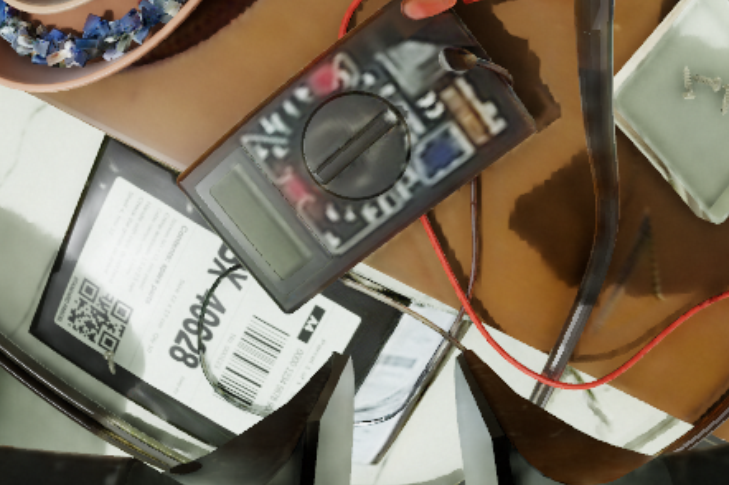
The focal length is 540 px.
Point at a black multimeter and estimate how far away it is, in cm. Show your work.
Position in the image: (330, 121)
Edge pixels: (226, 244), (484, 50)
Apparent size = √((484 - 226)² + (244 - 50)²) = 323 px
Physical size ≈ 12.3 cm
Distance from the camera = focal length · physical size / apparent size = 540 · 12.3 / 323 = 20.6 cm
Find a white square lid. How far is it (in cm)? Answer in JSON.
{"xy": [724, 157], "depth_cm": 22.1}
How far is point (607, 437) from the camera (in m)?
0.301
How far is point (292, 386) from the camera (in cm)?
28.0
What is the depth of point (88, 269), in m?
0.259
